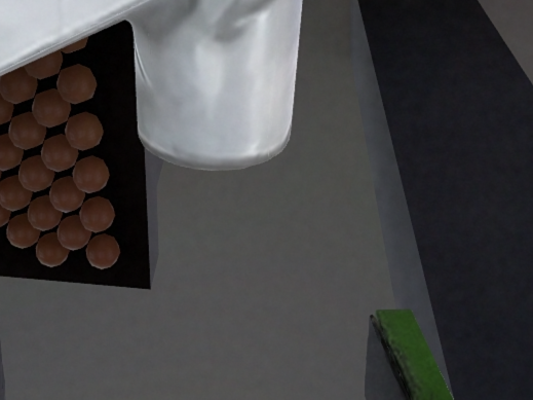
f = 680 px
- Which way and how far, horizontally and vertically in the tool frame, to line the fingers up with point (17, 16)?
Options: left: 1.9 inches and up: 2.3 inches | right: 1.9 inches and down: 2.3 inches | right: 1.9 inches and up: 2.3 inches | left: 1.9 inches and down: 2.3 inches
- left: 1.9 inches and up: 2.3 inches
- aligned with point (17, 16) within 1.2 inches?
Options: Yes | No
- No
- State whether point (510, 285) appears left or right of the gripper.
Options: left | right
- right
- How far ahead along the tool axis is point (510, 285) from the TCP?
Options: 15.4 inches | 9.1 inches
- 9.1 inches
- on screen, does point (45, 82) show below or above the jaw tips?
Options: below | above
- above
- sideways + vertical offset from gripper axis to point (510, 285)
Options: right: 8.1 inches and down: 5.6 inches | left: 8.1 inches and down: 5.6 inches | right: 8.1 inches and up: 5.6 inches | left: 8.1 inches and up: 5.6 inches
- right: 8.1 inches and down: 5.6 inches
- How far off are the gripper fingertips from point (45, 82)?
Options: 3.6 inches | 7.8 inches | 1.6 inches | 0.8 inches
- 7.8 inches
